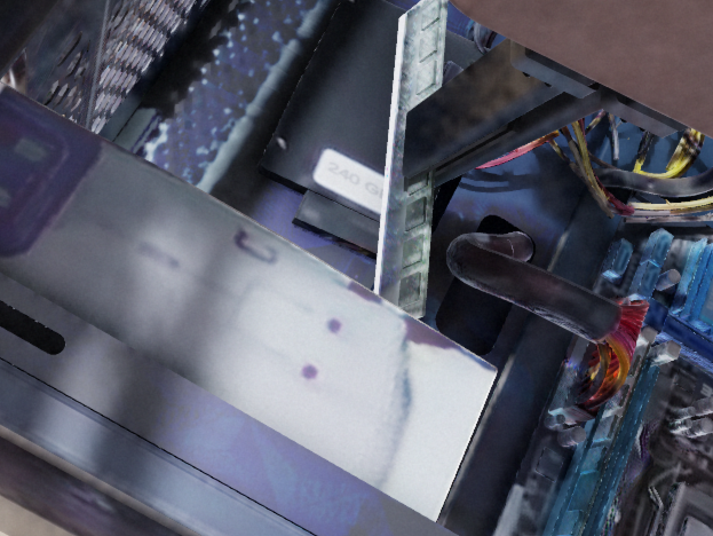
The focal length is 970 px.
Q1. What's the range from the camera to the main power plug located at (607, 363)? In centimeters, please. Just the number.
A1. 35.3

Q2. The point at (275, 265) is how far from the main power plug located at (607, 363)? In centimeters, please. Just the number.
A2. 18.6

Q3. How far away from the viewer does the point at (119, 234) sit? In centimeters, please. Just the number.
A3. 19.9

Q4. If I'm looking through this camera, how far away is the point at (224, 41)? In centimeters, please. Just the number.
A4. 39.1

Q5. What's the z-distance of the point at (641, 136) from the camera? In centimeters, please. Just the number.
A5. 45.2

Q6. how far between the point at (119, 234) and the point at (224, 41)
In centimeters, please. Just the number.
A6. 21.0

